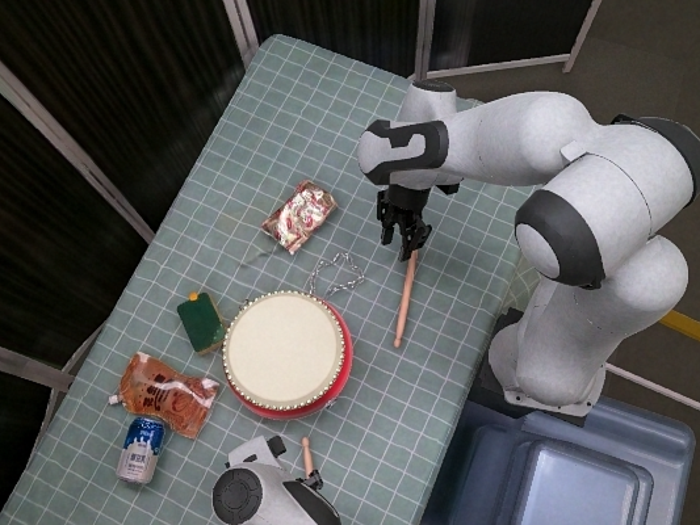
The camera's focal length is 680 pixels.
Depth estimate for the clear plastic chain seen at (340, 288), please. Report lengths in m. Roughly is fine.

1.4

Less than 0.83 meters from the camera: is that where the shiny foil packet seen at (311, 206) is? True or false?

false

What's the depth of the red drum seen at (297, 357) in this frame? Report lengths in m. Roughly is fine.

1.2

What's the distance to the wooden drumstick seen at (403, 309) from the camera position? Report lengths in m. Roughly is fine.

1.3

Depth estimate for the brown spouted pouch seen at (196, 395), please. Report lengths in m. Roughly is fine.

1.3

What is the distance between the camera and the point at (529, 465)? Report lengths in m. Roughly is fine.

1.2

